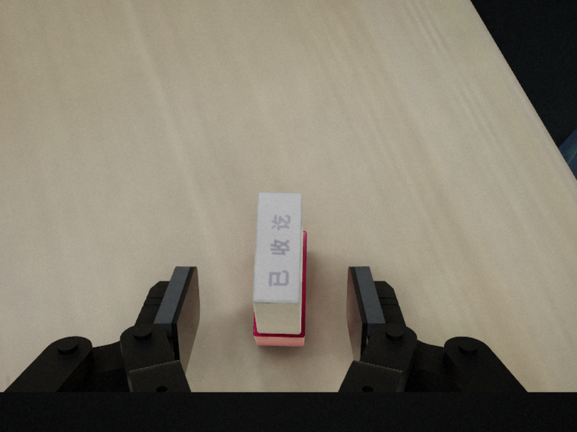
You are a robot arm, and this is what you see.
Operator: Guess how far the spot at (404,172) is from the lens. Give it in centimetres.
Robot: 25.2 centimetres
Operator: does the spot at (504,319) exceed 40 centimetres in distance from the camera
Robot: no
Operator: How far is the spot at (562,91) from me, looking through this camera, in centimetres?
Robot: 43.1 centimetres
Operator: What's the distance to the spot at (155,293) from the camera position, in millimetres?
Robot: 193 millimetres
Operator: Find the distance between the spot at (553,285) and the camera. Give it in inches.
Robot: 9.3 inches
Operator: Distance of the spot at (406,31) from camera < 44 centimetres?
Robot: yes
